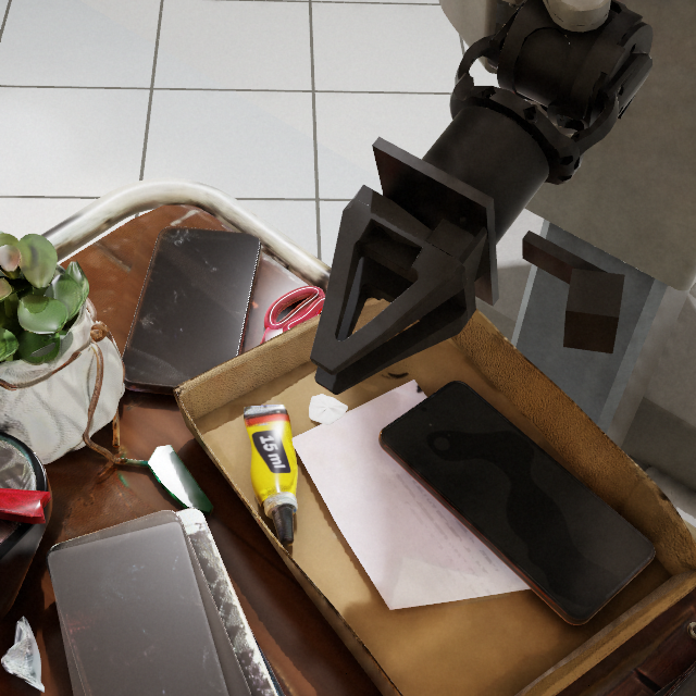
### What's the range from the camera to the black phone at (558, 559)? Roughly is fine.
24 in

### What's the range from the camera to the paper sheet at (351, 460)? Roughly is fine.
26 in

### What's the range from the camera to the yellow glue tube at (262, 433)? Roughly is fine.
26 in

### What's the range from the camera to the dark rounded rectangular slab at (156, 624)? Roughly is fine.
22 in

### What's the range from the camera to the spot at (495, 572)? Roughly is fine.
24 in

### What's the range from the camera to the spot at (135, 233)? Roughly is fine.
31 in

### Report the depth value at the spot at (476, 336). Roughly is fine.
28 in

